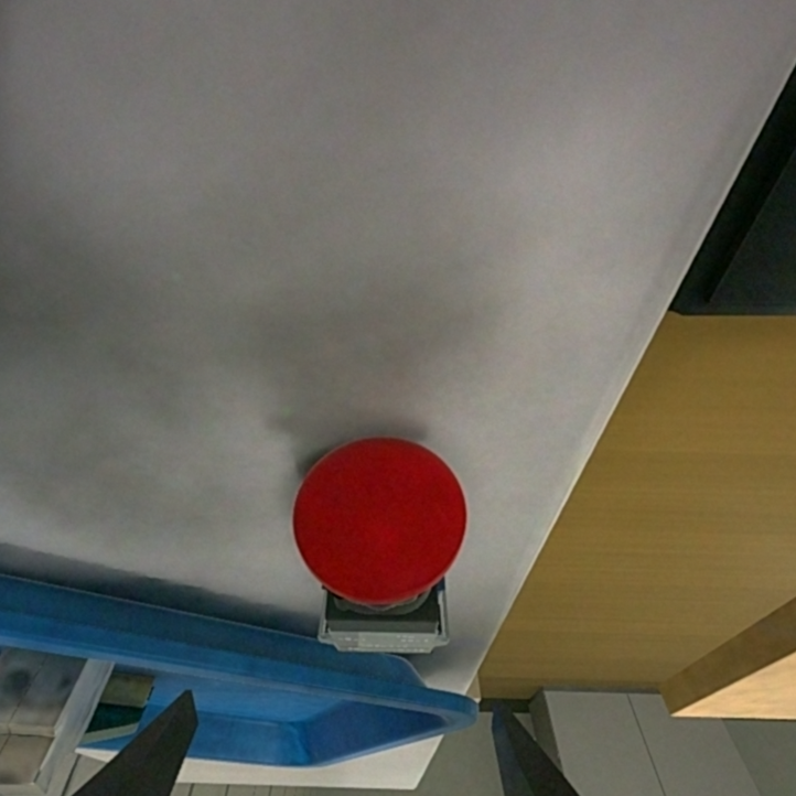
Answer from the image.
To aim at the spot at (519, 426), where should the TCP go, across and up or down, in cm? Roughly is fine.
right 4; up 6
Looking at the wrist feed, should the fingers be moved up or down to point at the spot at (39, 144)?
up
What's the left-right, up-down, front-back correction to get the jaws on the spot at (482, 373), in cm? Roughly is fine.
right 3; up 7; forward 2
How far ahead along the tool axis is the spot at (519, 426) from the TCP, in cm? Roughly is fine.
3
Could you tell me how far to the left or right the spot at (39, 144) is from the fingers, in cm? Roughly is fine.
left 4
